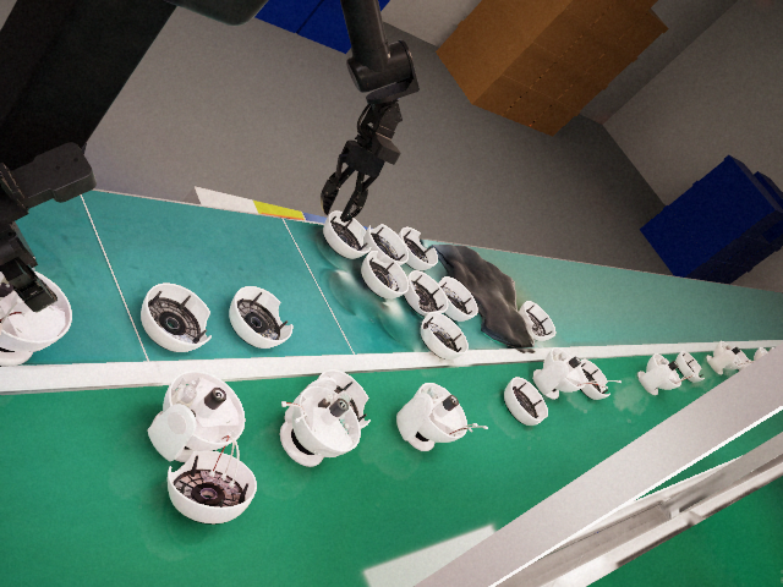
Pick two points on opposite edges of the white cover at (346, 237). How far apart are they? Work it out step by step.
Actual size: about 11.2 cm
Edges: (327, 217), (363, 254)
Size in the image = sqrt((363 - 327)^2 + (254 - 217)^2) = 52 px
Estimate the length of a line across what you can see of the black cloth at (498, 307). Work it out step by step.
Actual size: about 32.6 cm
Edges: (461, 245), (523, 348)
Size in the image = sqrt((523 - 461)^2 + (348 - 245)^2) = 120 px
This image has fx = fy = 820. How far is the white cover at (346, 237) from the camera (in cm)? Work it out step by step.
Depth = focal length * actual size / size in the image = 820 * 11.2 / 52 = 176.6 cm
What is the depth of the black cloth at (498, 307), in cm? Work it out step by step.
Depth = focal length * actual size / size in the image = 820 * 32.6 / 120 = 222.8 cm
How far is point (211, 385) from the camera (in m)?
1.184
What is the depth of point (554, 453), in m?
1.886
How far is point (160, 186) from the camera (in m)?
2.796
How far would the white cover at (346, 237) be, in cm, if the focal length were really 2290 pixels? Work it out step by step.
Depth = focal length * actual size / size in the image = 2290 * 11.2 / 52 = 493.2 cm
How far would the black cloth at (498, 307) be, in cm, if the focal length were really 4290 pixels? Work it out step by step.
Depth = focal length * actual size / size in the image = 4290 * 32.6 / 120 = 1165.5 cm
